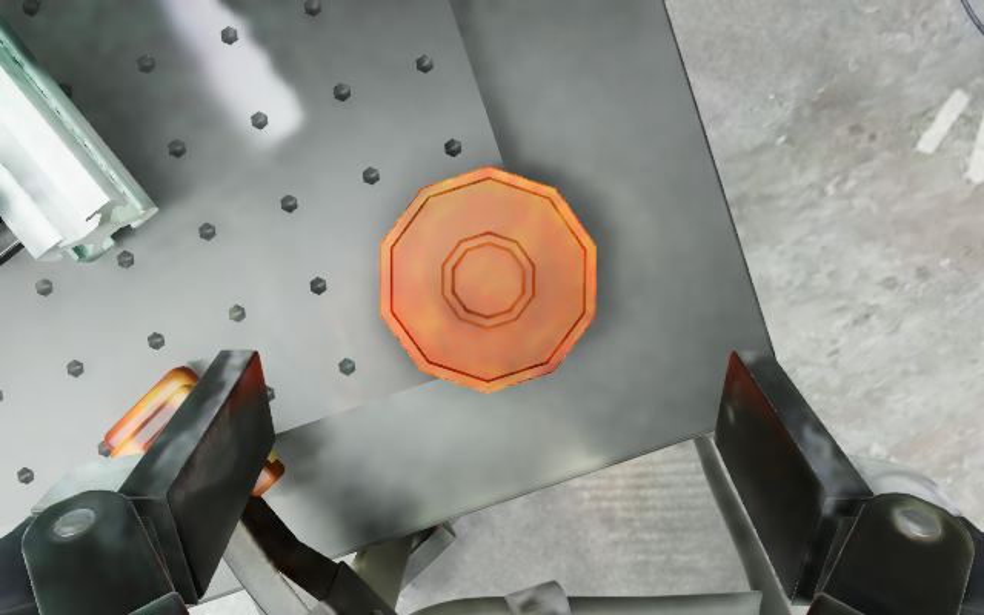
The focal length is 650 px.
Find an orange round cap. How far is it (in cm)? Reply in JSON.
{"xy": [508, 320], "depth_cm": 18.3}
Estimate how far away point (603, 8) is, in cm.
20.0
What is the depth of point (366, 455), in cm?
20.7
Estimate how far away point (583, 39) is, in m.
0.200
